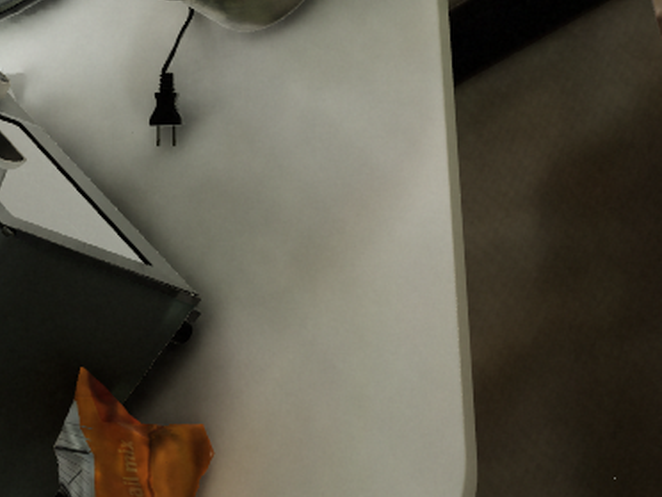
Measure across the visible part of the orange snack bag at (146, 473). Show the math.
Actual size ≈ 10.7 cm
Edge pixels: (59, 437), (195, 493)
Apparent size = √((195 − 59)² + (493 − 437)²) = 147 px
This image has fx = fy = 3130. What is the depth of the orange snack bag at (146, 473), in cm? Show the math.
Distance = focal length × actual size ÷ apparent size = 3130 × 10.7 ÷ 147 = 227.8 cm
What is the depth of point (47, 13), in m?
2.616
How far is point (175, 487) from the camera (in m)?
2.215
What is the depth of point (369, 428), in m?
2.133
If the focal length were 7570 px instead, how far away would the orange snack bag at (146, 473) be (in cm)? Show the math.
Distance = focal length × actual size ÷ apparent size = 7570 × 10.7 ÷ 147 = 551.0 cm
